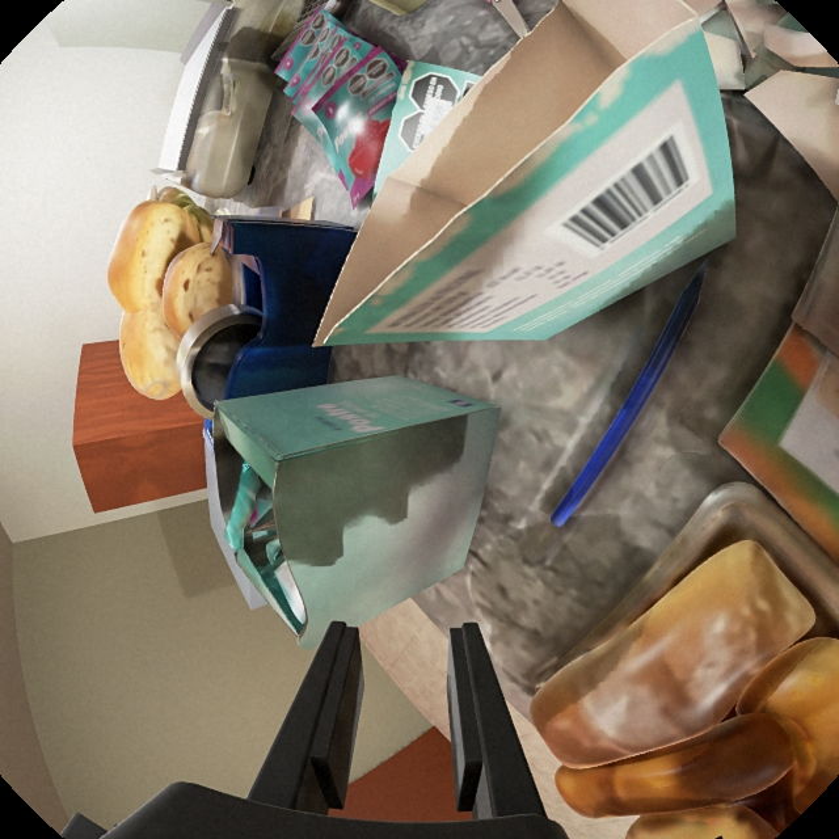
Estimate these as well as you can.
[INFO] L/R of the blue pen seen at (570, 500) w.r.t. gripper: right
[INFO] the pale green box seen at (361, 528) side relative to gripper (left/right): left
[INFO] L/R offset from the jaws to point (396, 407): left 0.3 inches
[INFO] point (789, 376) in-plane end effector correction: right 5.3 inches / up 3.0 inches
[INFO] pre-approach fingertip alignment for point (414, 202): right 0.1 inches / up 5.8 inches
[INFO] Vertical end effector aim correction toward the pale green box seen at (361, 528) (wrist cam): up
